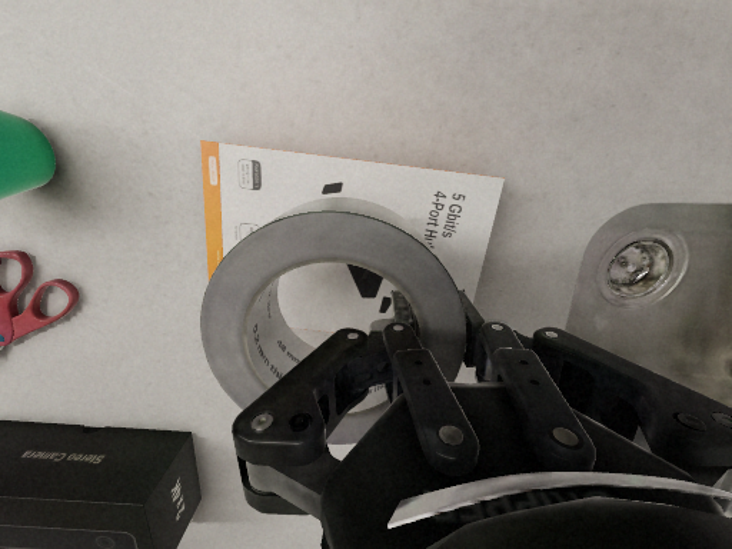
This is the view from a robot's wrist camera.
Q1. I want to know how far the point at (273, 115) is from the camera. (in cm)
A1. 22.7 centimetres

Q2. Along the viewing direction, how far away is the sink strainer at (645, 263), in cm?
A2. 45.0 centimetres

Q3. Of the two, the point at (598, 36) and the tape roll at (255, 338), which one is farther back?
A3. the point at (598, 36)

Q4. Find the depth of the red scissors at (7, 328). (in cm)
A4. 27.8 centimetres

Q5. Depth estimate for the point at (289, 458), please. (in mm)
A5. 77 millimetres

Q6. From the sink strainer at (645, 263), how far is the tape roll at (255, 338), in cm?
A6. 54.5 centimetres

